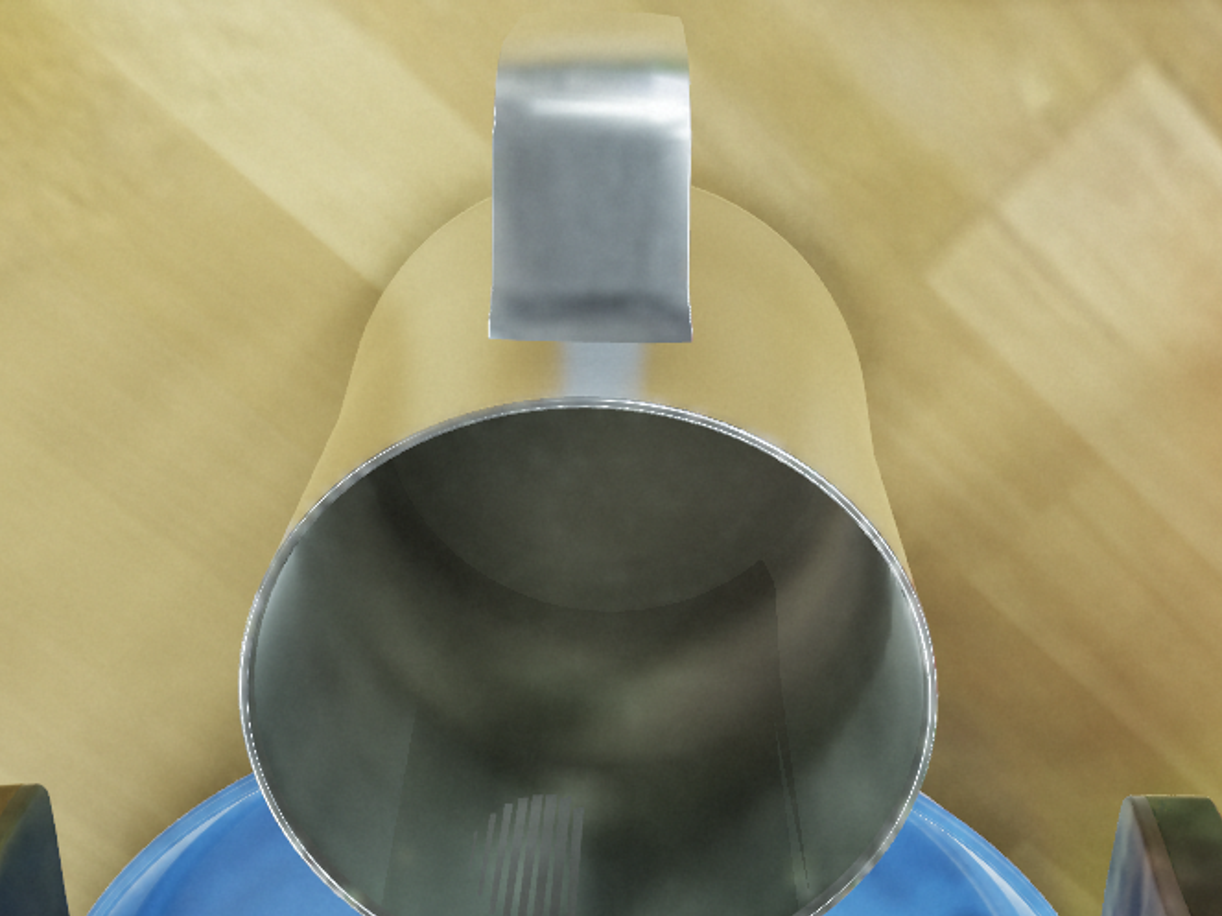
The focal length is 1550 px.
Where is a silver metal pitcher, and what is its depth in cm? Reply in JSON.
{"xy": [579, 520], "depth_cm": 23.1}
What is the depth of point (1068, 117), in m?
0.206
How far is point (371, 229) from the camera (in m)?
0.212
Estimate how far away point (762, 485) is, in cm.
22.9
